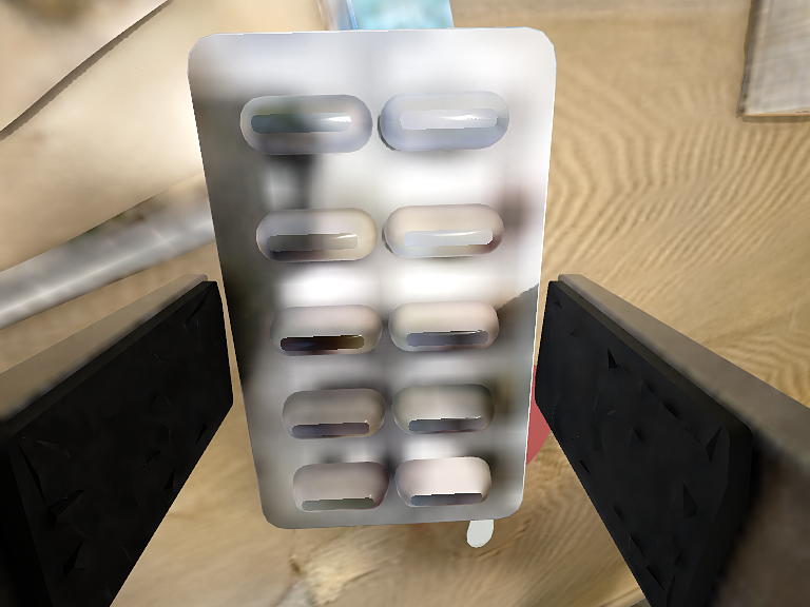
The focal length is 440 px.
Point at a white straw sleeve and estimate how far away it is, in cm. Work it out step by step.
Location: (165, 216)
Edges: (92, 227), (115, 282)
Span in pixels = √((115 - 92)² + (282 - 227)²) = 60 px
Real span ≈ 2.3 cm
Depth = focal length · real span / span in pixels = 440 · 2.3 / 60 = 16.9 cm
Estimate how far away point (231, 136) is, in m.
0.07
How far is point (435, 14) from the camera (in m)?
0.16
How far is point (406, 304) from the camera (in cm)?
7.7
